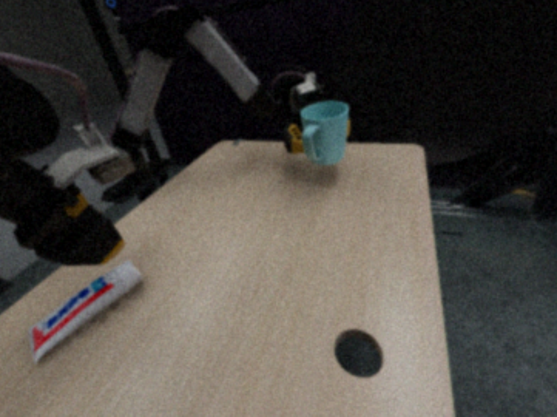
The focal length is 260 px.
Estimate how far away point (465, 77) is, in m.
1.306
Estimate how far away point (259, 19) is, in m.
1.496
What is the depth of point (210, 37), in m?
0.545
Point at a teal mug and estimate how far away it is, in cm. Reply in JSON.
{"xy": [321, 128], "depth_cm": 47.8}
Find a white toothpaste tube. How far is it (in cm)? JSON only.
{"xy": [111, 283], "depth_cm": 38.6}
